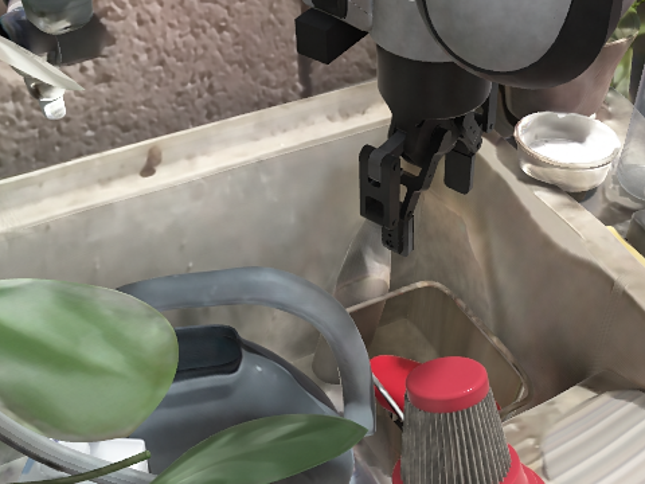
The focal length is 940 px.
(1) How far away does the white round tub at pixel column 582, row 147 sit from the point where this was shot? Round it.
Solution: 74 cm
(2) depth from camera for the spot at column 233, row 386
Round it.
Solution: 66 cm
(3) What is the range offset of the spot at column 335, row 383 behind the spot at column 27, row 39? Round it.
Solution: 45 cm
(4) The spot at column 593, row 262 closer than 80 cm to the lens? Return a boolean.
Solution: true
